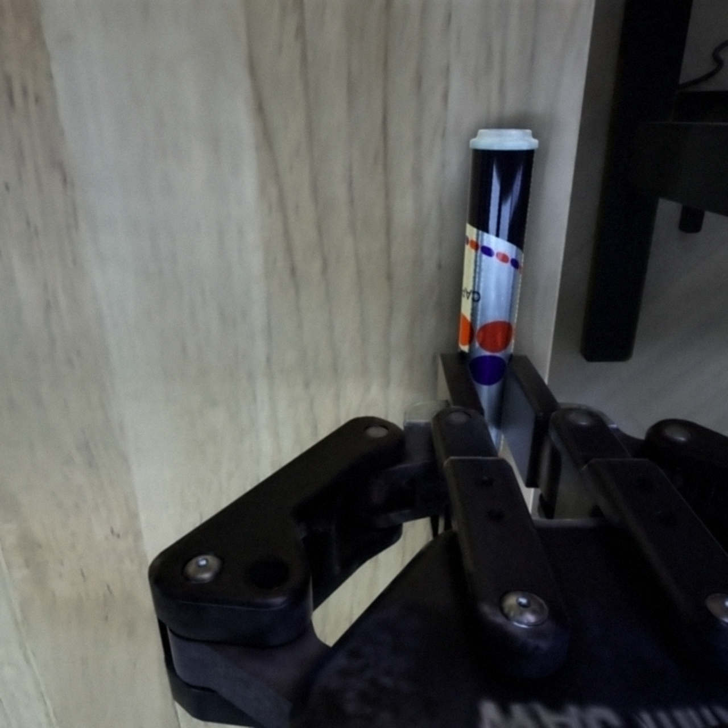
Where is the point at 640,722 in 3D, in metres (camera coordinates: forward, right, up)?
(0.066, 0.031, -0.041)

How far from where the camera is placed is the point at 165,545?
0.685 ft

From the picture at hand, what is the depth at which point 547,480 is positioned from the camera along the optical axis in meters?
0.132

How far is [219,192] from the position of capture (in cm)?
16.1

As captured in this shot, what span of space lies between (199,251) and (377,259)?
51mm

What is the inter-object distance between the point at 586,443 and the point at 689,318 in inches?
36.30

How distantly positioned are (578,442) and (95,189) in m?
0.140

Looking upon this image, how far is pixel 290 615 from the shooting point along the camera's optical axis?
0.267 feet

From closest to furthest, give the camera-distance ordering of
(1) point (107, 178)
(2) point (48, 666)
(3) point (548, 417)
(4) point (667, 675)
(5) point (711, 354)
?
(4) point (667, 675), (3) point (548, 417), (1) point (107, 178), (2) point (48, 666), (5) point (711, 354)

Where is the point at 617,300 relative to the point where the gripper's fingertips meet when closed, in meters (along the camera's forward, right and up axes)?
(0.688, 0.341, 0.100)

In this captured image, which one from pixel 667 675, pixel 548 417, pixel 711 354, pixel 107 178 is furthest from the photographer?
pixel 711 354

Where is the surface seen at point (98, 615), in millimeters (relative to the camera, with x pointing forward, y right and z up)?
(222, -101, -96)

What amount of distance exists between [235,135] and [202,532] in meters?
0.108

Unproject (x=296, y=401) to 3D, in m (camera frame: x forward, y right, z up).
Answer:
(0.187, -0.022, -0.012)

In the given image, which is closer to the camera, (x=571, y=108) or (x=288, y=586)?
(x=288, y=586)

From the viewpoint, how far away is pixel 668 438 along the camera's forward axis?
4.68 inches

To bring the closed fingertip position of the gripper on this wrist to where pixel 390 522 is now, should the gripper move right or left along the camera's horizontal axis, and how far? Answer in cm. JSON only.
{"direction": "left", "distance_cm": 2.9}

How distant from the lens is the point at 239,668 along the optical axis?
80 millimetres

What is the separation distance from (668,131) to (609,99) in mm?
149

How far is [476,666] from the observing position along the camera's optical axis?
0.072m

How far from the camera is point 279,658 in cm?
8.1

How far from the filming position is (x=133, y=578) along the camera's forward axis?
21.5cm

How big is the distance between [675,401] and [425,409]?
96.7cm

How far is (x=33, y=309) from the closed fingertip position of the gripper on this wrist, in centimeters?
13.5

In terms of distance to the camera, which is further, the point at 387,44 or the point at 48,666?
the point at 48,666

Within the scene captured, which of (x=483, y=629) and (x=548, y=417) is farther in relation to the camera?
(x=548, y=417)

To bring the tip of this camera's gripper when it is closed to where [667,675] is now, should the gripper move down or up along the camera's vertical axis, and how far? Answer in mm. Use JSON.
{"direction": "down", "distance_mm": 32}
